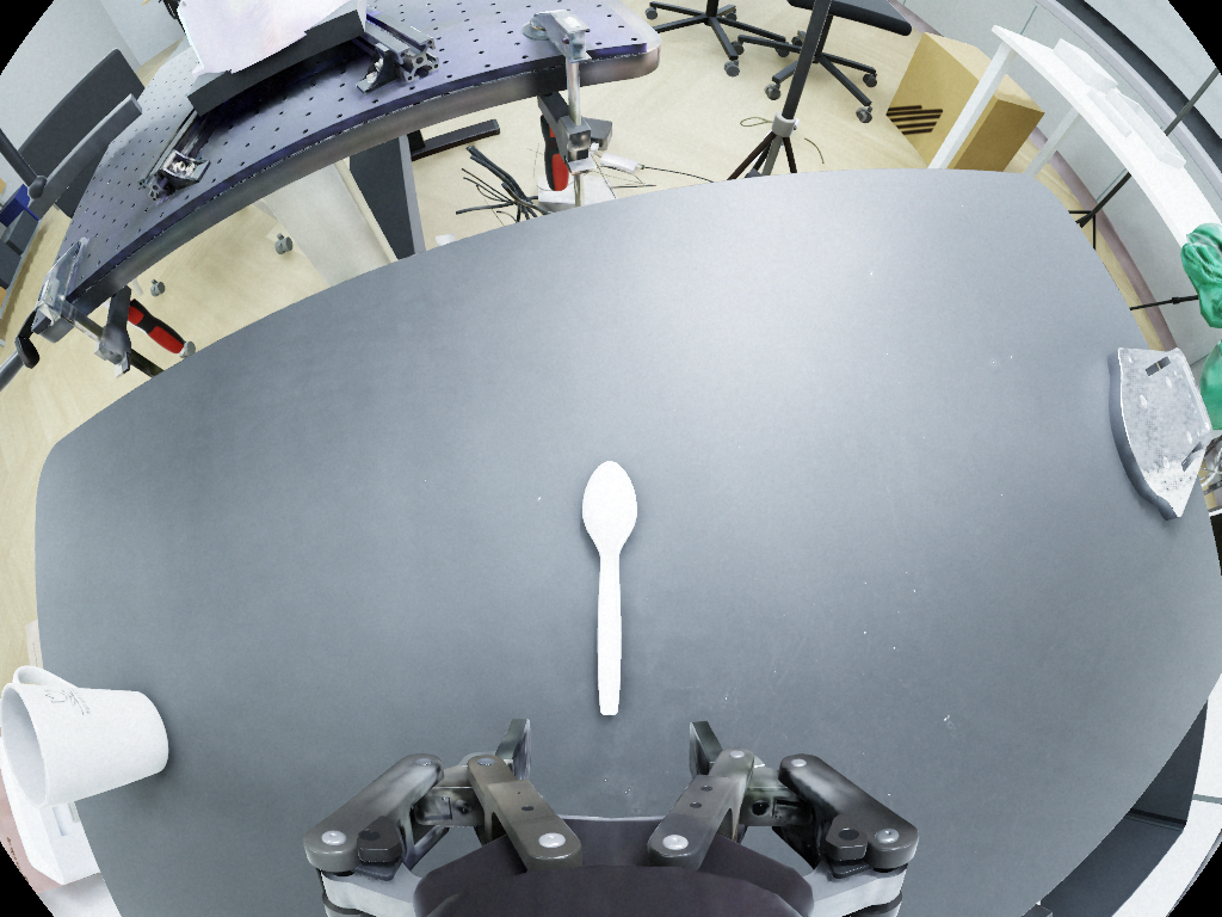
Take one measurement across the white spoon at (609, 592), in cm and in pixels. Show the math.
Physical size ≈ 14.4 cm
Endpoints: (609, 460), (609, 713)
Size in pixels = 713 - 460 = 253 px
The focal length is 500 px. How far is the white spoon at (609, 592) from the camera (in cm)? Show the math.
Distance = focal length · physical size / size in pixels = 500 · 14.4 / 253 = 28.5 cm
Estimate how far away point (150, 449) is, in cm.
29.6
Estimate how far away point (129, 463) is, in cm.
29.3
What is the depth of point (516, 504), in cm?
28.7
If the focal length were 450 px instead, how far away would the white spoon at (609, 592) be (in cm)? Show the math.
Distance = focal length · physical size / size in pixels = 450 · 14.4 / 253 = 25.6 cm
